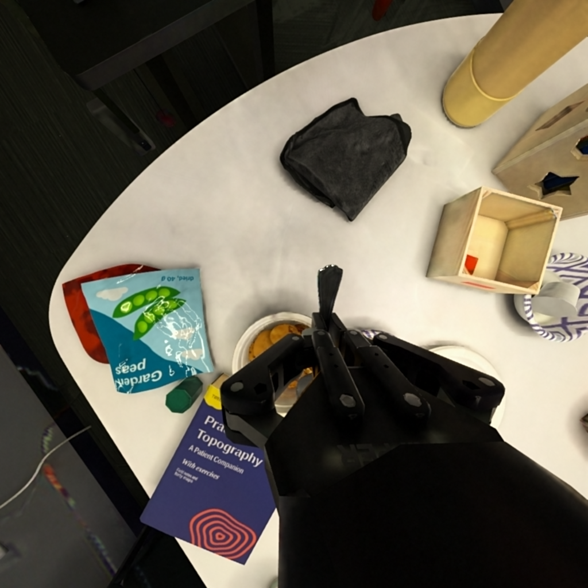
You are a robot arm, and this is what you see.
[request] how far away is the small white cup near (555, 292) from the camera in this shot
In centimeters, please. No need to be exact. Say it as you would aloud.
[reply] thirty centimetres
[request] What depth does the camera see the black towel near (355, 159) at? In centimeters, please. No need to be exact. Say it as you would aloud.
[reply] twenty-seven centimetres
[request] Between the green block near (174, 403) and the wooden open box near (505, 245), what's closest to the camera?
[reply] the green block
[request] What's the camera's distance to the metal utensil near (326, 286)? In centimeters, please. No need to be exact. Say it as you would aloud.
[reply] fourteen centimetres
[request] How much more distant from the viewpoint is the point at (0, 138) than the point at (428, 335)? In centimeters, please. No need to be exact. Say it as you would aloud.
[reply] sixty-one centimetres
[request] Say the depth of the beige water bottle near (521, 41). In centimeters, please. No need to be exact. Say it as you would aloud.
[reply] twenty-one centimetres
